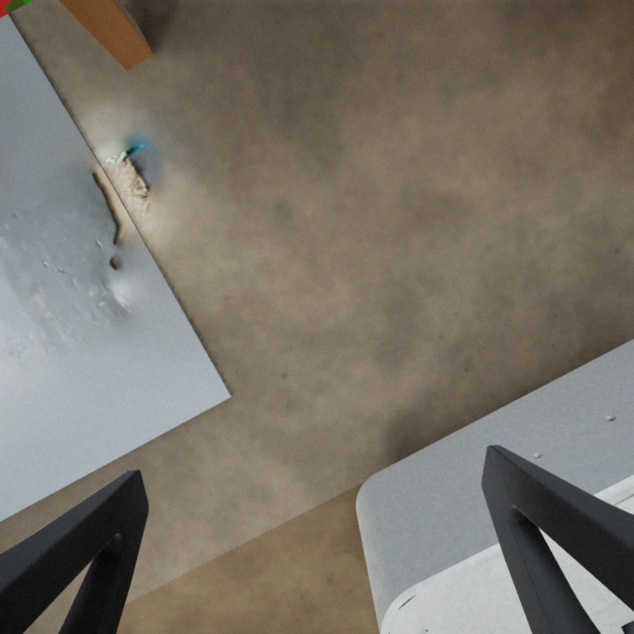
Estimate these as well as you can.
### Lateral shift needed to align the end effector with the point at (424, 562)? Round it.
It's 10 centimeters right.

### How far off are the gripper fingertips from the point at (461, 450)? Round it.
Looks like 43 centimeters.

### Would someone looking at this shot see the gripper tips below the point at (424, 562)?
No.

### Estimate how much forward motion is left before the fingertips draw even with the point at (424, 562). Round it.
The point at (424, 562): 16 centimeters.

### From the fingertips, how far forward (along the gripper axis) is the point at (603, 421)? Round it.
25 centimeters more.

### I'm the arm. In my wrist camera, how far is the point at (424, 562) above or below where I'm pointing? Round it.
26 centimeters down in the wrist view.

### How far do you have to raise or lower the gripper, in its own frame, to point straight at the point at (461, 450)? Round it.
Move 25 centimeters down.

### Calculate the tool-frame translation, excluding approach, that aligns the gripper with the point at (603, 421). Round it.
Shift 29 centimeters right and 17 centimeters down.

